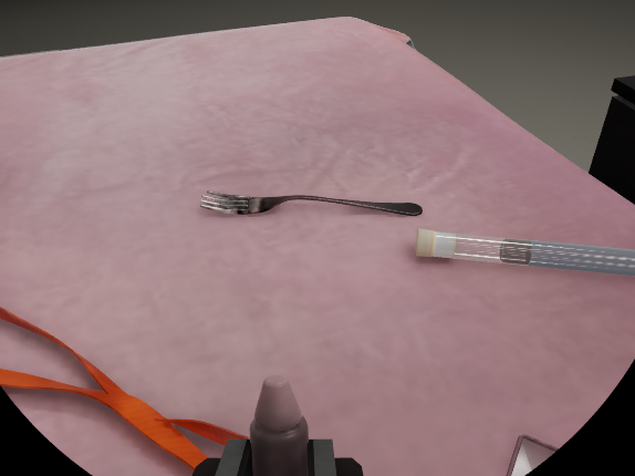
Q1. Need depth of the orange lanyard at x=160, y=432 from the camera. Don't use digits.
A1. Thirty-five centimetres

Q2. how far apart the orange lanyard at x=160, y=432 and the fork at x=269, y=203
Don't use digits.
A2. Twenty-four centimetres

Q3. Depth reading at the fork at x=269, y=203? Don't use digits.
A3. Fifty-four centimetres

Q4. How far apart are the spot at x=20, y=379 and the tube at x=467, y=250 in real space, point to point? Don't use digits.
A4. Thirty-two centimetres

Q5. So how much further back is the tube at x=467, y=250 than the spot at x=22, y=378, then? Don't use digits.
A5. Nine centimetres

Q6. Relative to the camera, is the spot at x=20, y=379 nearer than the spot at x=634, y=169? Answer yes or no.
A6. Yes

